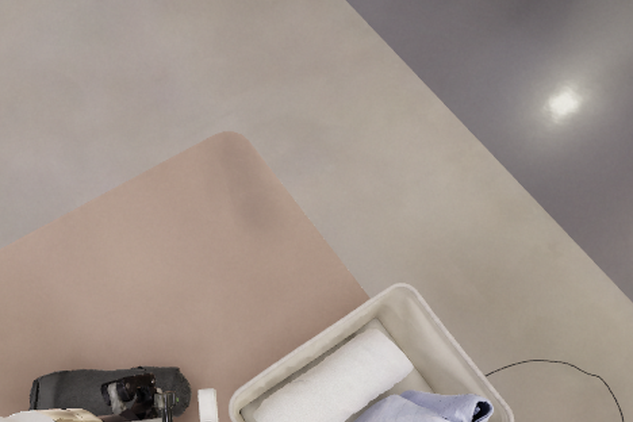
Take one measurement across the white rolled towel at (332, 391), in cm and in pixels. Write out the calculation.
Actual size ~ 8.0 cm
Edges: (313, 366), (350, 416)
Size in pixels = sqrt((350 - 313)**2 + (416 - 366)**2) = 62 px
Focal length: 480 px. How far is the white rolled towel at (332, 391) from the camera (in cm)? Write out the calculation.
Distance from the camera = focal length * actual size / size in pixels = 480 * 8.0 / 62 = 61.9 cm
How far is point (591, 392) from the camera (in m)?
1.57
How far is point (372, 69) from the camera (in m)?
2.02
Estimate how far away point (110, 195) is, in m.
0.83
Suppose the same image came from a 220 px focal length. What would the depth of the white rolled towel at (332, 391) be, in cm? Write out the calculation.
Distance from the camera = focal length * actual size / size in pixels = 220 * 8.0 / 62 = 28.4 cm
